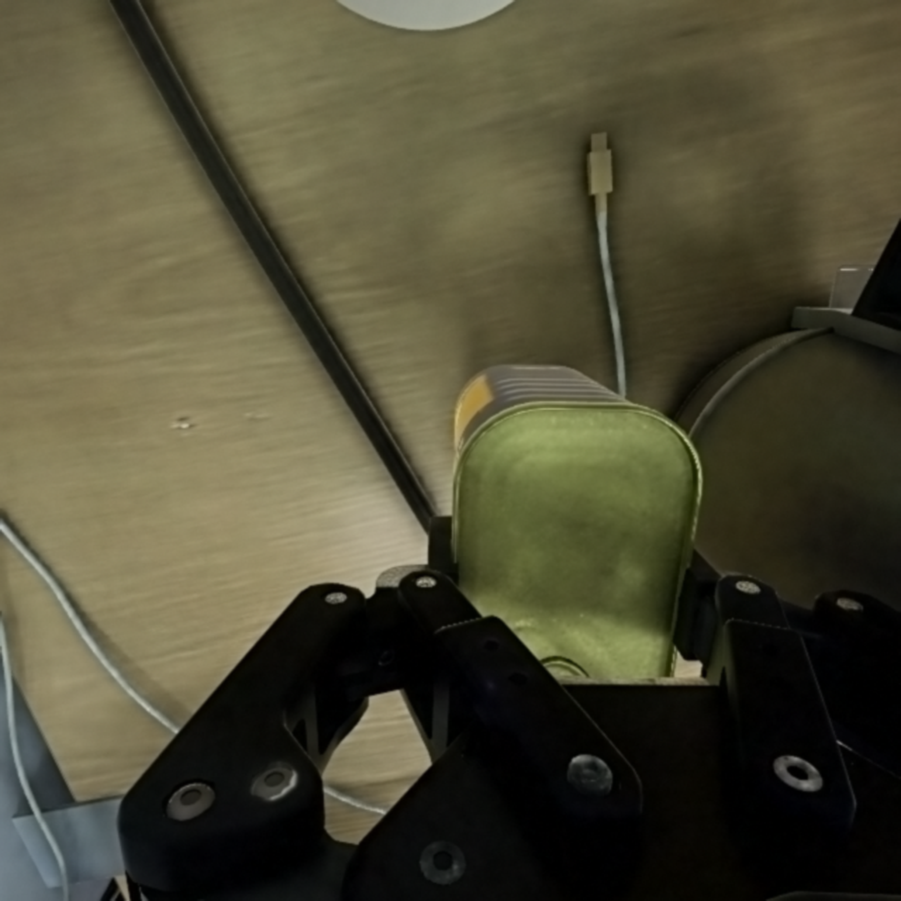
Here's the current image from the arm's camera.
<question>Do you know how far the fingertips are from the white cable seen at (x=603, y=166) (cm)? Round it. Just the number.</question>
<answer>17</answer>
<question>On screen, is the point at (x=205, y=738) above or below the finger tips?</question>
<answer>below</answer>
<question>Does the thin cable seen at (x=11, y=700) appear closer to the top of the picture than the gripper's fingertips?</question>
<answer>no</answer>
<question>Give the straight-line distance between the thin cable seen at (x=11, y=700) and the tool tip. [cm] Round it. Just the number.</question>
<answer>31</answer>
